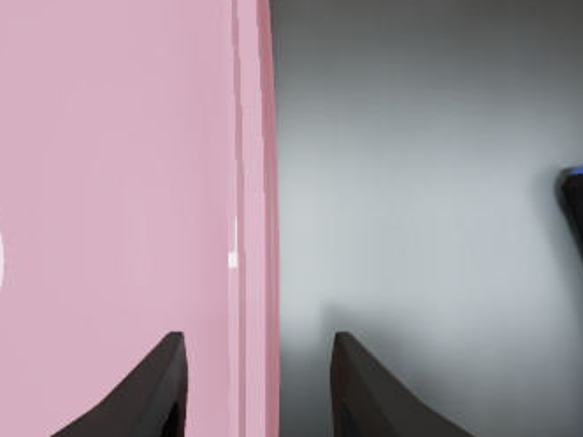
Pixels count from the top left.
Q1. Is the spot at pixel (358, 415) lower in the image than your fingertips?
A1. Yes

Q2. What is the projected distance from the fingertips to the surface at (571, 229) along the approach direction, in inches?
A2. 1.4 in

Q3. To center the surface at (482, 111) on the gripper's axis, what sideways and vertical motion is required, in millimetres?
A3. Right: 69 mm, up: 40 mm

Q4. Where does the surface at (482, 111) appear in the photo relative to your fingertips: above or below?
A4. Above

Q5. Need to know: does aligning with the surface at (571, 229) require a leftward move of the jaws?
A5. No

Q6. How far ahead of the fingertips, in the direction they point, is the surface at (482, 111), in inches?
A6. 2.1 in

